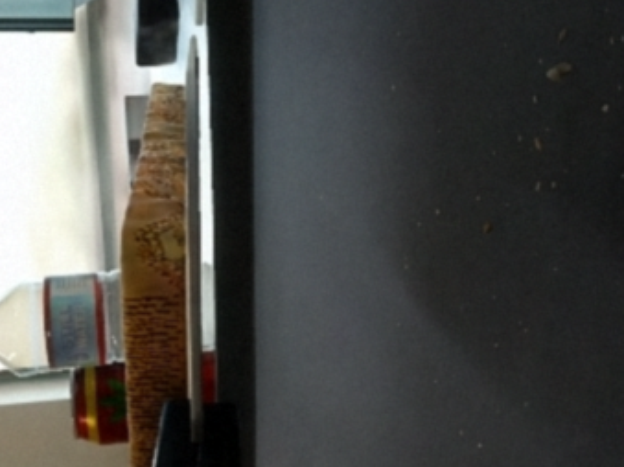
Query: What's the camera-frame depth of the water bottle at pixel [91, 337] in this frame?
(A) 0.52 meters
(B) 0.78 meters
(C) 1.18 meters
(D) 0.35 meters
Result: A
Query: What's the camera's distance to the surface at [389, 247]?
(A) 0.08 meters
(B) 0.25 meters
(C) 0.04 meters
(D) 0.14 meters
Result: B
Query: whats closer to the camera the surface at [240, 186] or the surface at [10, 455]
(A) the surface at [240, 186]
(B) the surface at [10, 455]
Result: A
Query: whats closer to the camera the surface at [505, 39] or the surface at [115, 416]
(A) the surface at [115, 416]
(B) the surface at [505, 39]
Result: B
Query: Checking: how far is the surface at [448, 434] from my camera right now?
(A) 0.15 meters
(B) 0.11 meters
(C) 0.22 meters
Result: C
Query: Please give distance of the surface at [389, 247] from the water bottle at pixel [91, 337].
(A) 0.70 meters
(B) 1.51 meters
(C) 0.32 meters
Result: C
